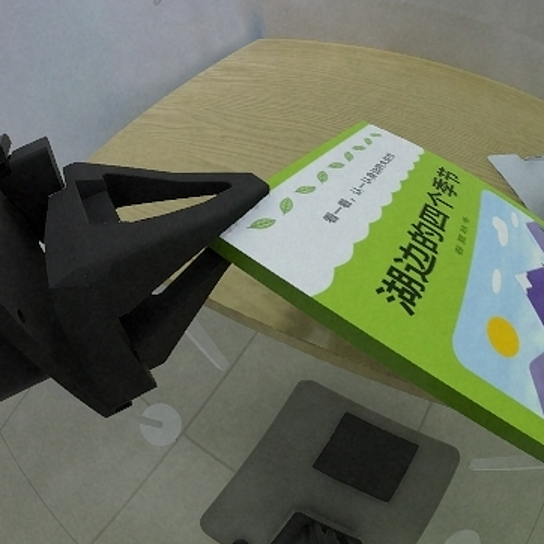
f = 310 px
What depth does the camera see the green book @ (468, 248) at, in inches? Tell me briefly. 4.5 inches, roughly.
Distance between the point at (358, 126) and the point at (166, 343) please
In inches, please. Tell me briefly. Approximately 6.7 inches.
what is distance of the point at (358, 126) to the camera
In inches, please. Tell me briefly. Somewhere near 7.1 inches.
